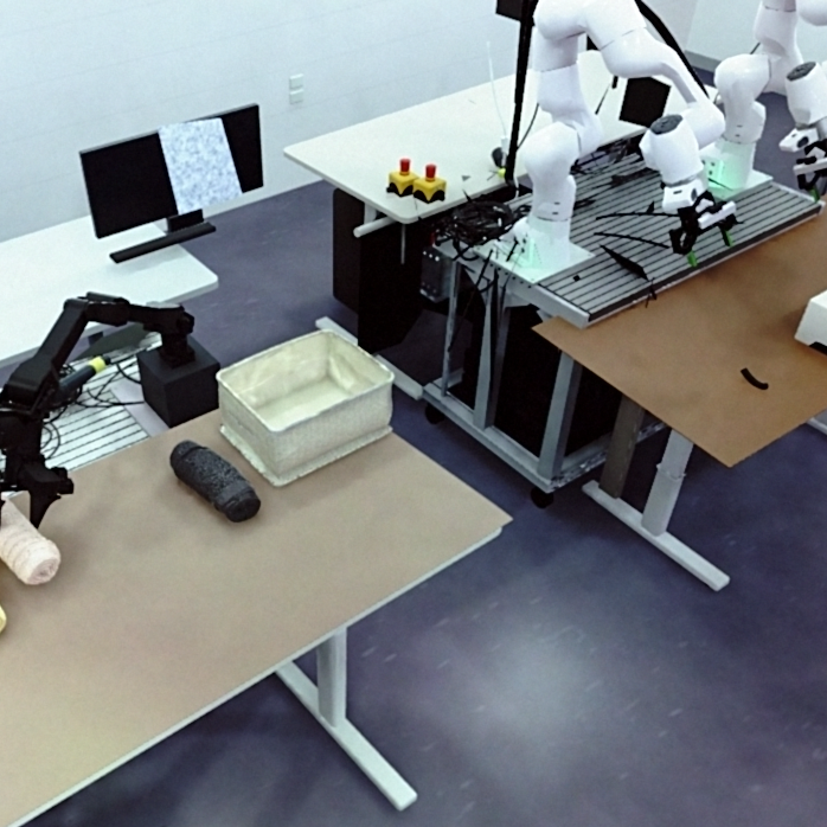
<question>Edge to edge, how wide is the beige basket at (x=311, y=425)? (Unit: feet)</question>
<answer>1.1</answer>
<question>From where this photo was taken, how far away is the pink rolled towel at (x=38, y=556)? (Unit: feet)</question>
<answer>4.9</answer>
<question>What's the camera's distance to the dark gray rolled towel at (x=218, y=479)? (Unit: feet)</question>
<answer>5.4</answer>
